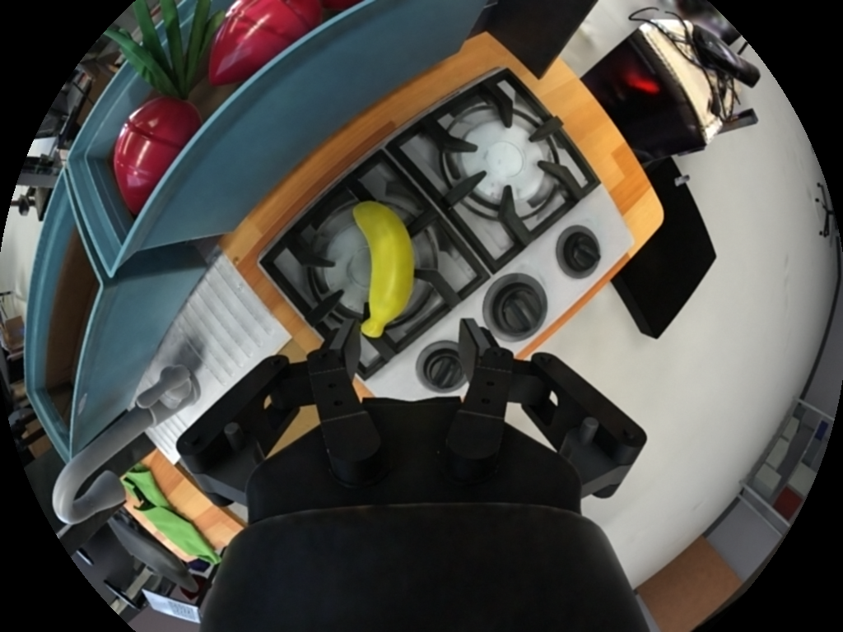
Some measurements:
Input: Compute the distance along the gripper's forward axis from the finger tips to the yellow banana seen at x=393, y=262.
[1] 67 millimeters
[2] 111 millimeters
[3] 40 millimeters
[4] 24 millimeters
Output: 3
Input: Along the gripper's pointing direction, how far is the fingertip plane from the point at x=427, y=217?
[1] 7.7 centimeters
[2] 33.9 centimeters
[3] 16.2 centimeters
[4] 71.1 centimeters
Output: 1
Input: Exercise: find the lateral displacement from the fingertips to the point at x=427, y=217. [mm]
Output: right: 14 millimeters
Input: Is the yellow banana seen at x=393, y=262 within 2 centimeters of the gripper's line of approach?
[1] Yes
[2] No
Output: 2
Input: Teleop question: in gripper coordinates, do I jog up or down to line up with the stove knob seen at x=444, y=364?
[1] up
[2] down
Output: 2
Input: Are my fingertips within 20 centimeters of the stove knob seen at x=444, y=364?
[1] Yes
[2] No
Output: 1
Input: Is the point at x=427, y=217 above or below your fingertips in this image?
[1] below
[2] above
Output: 2
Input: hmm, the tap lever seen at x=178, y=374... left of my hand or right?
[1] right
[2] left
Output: 2
